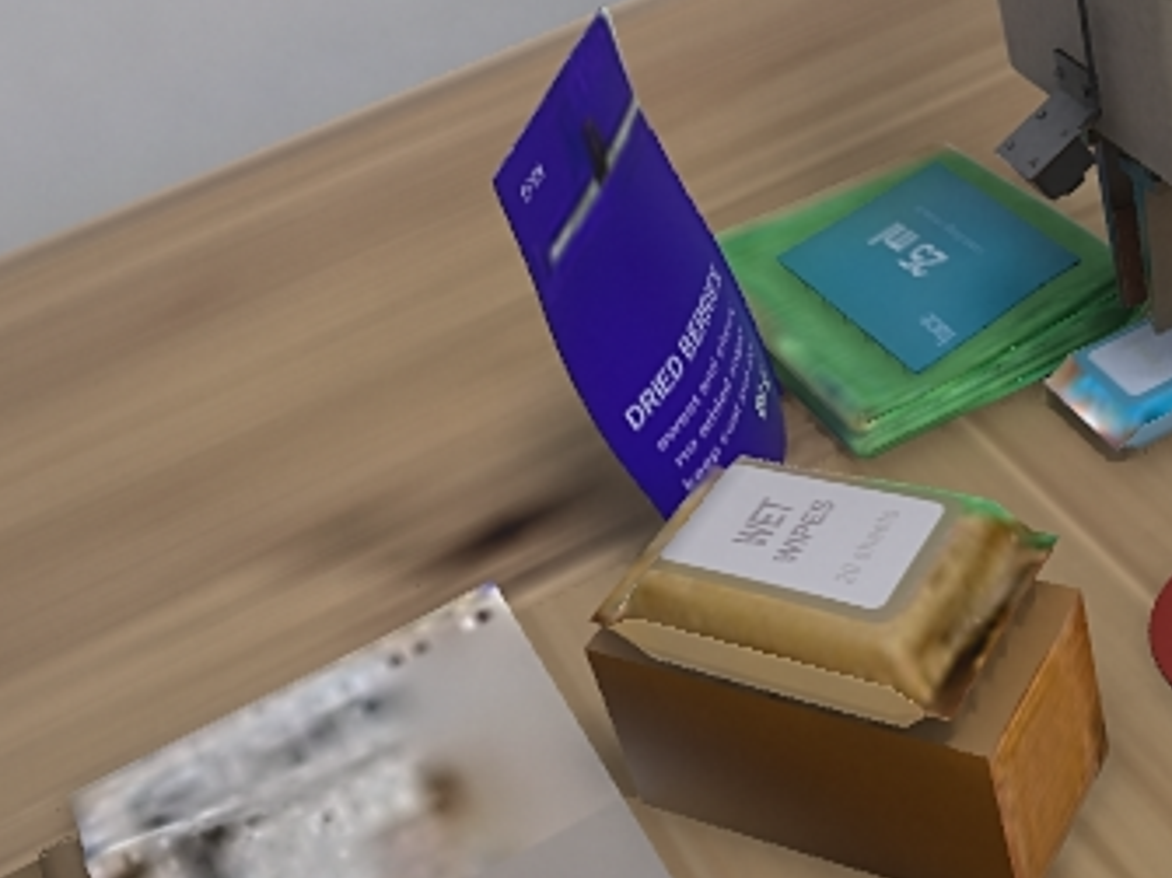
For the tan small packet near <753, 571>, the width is 0.076 metres.
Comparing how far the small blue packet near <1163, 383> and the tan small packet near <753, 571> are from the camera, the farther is the small blue packet.
